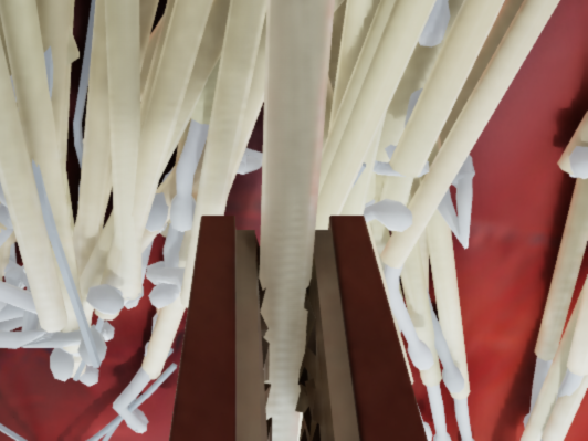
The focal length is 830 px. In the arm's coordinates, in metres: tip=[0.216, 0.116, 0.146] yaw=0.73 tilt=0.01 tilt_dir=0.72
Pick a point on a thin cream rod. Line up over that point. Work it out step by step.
Thin cream rod: pixel (566, 411)
Going straight down, the gripper lands at: (263, 83)
Offset right in the image ~ 0.073 m
Offset up in the image ~ -0.091 m
Image right, in the arm's axes = (cos(yaw), sin(yaw)) = (cos(0.73), sin(0.73)) = (0.745, 0.667)
Image up, in the arm's axes = (-sin(yaw), cos(yaw)) = (-0.667, 0.745)
Move = offset right * image right + offset up * image up = 0.073 * (0.745, 0.667) + (-0.091) * (-0.667, 0.745) = (0.115, -0.019) m
Target = tip + move = (0.216, 0.116) + (0.115, -0.019) = (0.331, 0.097) m
Length of the move = sqrt(0.115**2 + (-0.019)**2) = 0.117 m
Already lined up (within 0.02 m)? 0.117 >= 0.02, so no
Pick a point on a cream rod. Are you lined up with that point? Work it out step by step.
Cream rod: pixel (117, 33)
Going straight down, the gripper lands at: (263, 83)
Offset right in the image ~ -0.021 m
Offset up in the image ~ 0.012 m
Image right, in the arm's axes = (cos(yaw), sin(yaw)) = (cos(0.73), sin(0.73)) = (0.745, 0.667)
Image up, in the arm's axes = (-sin(yaw), cos(yaw)) = (-0.667, 0.745)
Move = offset right * image right + offset up * image up = -0.021 * (0.745, 0.667) + 0.012 * (-0.667, 0.745) = (-0.024, -0.005) m
Target = tip + move = (0.216, 0.116) + (-0.024, -0.005) = (0.192, 0.111) m
Length of the move = sqrt((-0.024)**2 + (-0.005)**2) = 0.025 m
Lined up (within 0.02 m)? 0.025 >= 0.02, so no
